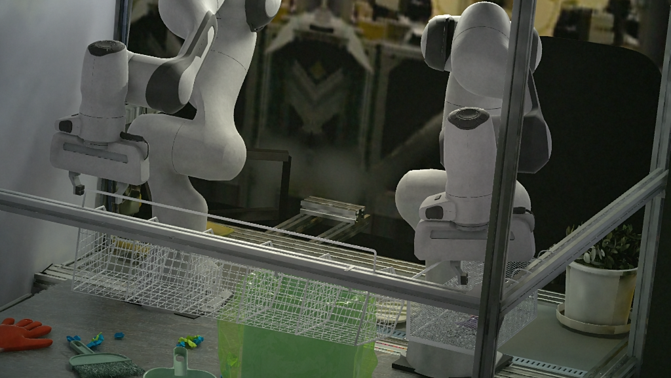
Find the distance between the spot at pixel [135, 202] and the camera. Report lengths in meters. Roughly 5.37 metres
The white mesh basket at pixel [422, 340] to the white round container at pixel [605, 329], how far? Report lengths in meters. Roughly 1.12 metres
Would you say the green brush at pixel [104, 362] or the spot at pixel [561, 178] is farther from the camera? The spot at pixel [561, 178]
